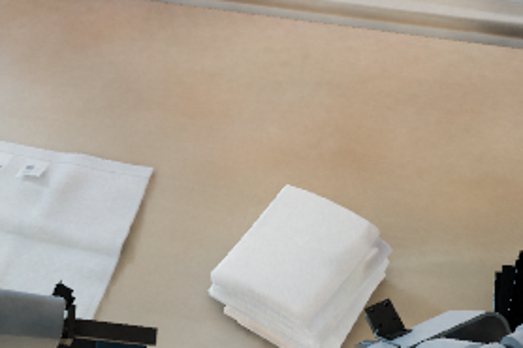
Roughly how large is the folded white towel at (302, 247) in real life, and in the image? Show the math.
True size: about 15.3 cm
Edge pixels: (259, 298), (338, 205)
Size in the image = sqrt((338 - 259)^2 + (298 - 205)^2) = 122 px
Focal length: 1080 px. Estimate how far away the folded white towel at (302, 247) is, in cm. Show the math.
Depth = focal length * true size / size in the image = 1080 * 15.3 / 122 = 135.4 cm
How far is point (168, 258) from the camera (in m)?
1.431
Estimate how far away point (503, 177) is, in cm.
148.1
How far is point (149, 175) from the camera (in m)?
1.512
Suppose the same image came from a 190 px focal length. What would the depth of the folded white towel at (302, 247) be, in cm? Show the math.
Depth = focal length * true size / size in the image = 190 * 15.3 / 122 = 23.8 cm
